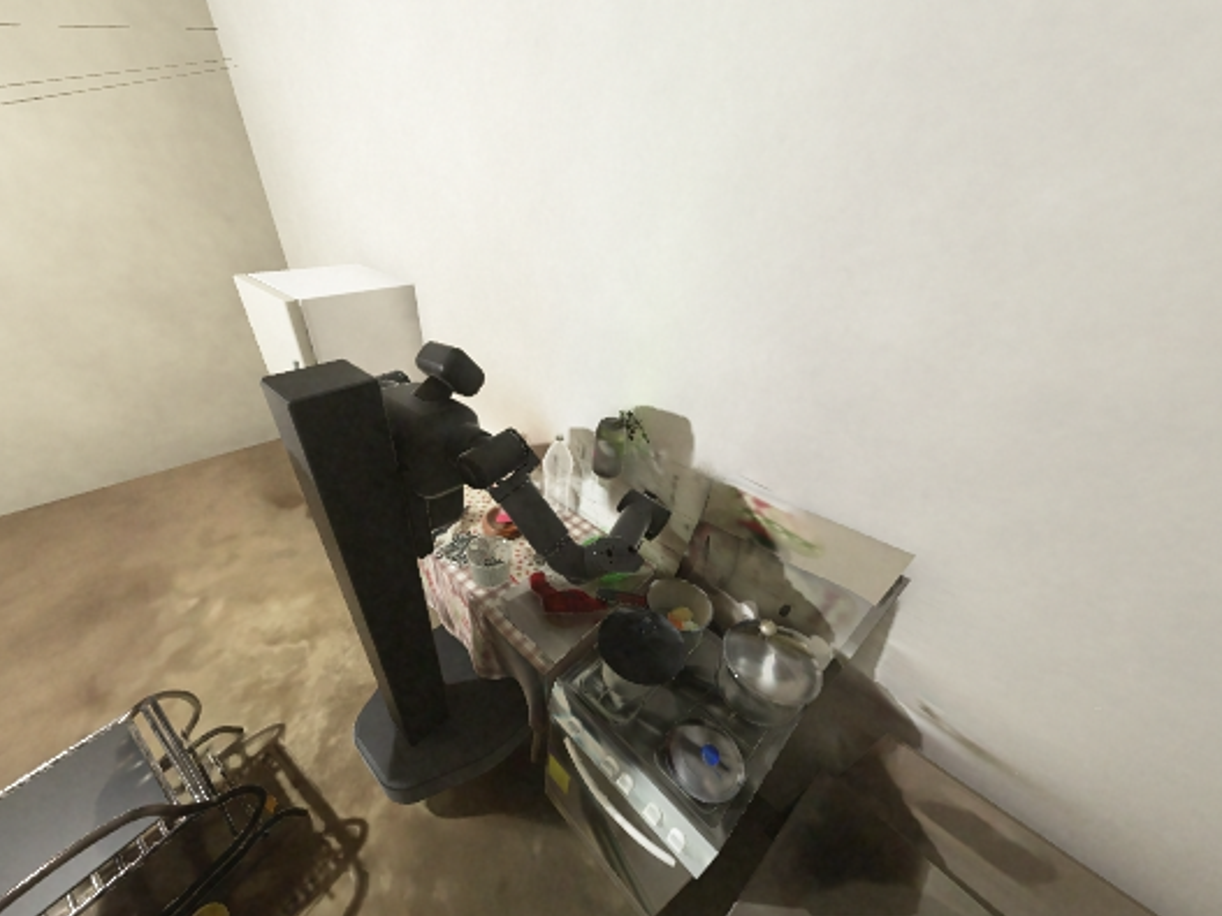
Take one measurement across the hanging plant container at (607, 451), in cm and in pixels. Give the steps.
Real size ≈ 22.5 cm
Edges: (599, 477), (622, 410)
Apparent size = √((622 - 599)² + (477 - 410)²) = 71 px
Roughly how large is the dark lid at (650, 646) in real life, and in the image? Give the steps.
Real size ≈ 21.0 cm
Edges: (598, 646), (685, 646)
Apparent size = 685 - 598 = 87 px
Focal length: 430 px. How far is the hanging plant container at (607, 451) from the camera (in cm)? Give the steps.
Depth = focal length · real size / apparent size = 430 · 22.5 / 71 = 136.3 cm
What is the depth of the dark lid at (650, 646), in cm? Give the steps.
Depth = focal length · real size / apparent size = 430 · 21.0 / 87 = 103.8 cm
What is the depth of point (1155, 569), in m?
0.693
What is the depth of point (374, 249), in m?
2.058
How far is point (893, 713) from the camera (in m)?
1.126
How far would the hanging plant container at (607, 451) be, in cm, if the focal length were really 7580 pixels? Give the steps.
Depth = focal length · real size / apparent size = 7580 · 22.5 / 71 = 2402.1 cm
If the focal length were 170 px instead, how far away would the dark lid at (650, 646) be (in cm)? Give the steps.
Depth = focal length · real size / apparent size = 170 · 21.0 / 87 = 41.0 cm
